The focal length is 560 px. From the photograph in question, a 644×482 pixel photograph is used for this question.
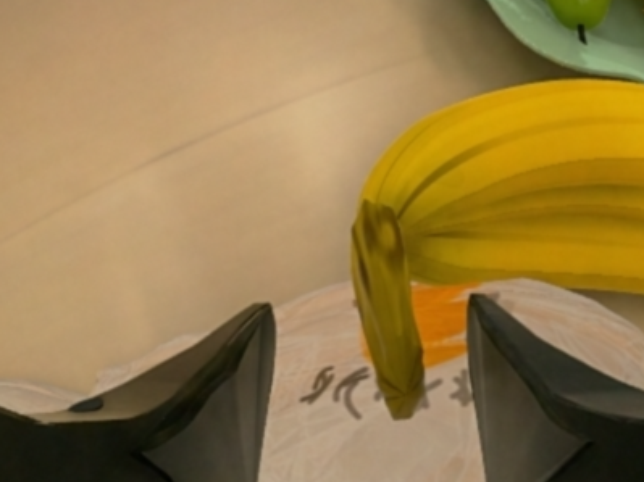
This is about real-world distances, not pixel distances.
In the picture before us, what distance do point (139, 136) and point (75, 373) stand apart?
4.67 inches

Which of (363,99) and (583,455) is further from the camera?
(363,99)

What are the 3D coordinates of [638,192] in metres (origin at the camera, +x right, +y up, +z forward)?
(0.113, 0.021, 0.180)

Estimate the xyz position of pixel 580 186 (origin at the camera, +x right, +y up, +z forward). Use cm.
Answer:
(9.0, 2.1, 18.3)

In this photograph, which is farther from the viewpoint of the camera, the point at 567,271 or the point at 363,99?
the point at 363,99

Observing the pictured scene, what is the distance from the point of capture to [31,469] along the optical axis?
48mm

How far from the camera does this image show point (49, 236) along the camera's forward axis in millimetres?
264

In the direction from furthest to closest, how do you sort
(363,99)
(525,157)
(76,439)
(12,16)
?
(12,16)
(363,99)
(525,157)
(76,439)

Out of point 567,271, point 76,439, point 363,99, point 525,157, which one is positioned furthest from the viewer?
point 363,99

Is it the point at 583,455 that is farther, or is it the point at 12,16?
the point at 12,16

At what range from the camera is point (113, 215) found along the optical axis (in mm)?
261

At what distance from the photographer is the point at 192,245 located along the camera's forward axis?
250 millimetres

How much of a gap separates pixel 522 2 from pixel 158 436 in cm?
24.3

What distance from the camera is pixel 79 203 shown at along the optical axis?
26.6 centimetres

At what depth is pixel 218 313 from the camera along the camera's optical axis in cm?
24.0

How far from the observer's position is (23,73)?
29.9cm

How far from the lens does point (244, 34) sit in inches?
11.04

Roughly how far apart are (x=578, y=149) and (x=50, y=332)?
24.0 centimetres

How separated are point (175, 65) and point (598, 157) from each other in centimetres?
21.2

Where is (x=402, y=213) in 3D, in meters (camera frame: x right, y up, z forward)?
(0.024, 0.008, 0.169)

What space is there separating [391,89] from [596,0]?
105 mm

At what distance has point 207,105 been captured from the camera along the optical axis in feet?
0.887

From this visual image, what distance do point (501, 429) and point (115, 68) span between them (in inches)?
10.70
